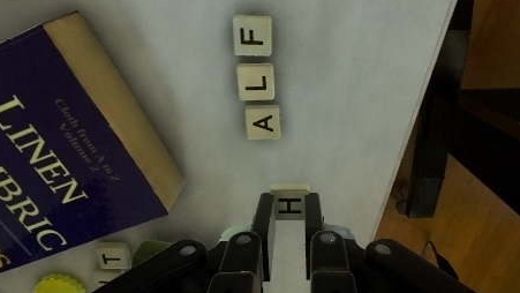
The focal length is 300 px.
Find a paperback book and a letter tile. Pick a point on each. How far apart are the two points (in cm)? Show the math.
Paperback book: pixel (55, 180), depth ~ 15.2 cm
Letter tile: pixel (264, 118), depth ~ 16.7 cm
Offset in the image plane ~ 10.9 cm
Depth offset = 16.7 - 15.2 = 1.5 cm
Straight-line distance = sqrt(offset in the image plane**2 + depth offset**2) = sqrt(10.9**2 + 1.5**2) = 11.0 cm
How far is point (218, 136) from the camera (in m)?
0.176
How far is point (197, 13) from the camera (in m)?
0.151
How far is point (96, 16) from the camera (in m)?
0.150
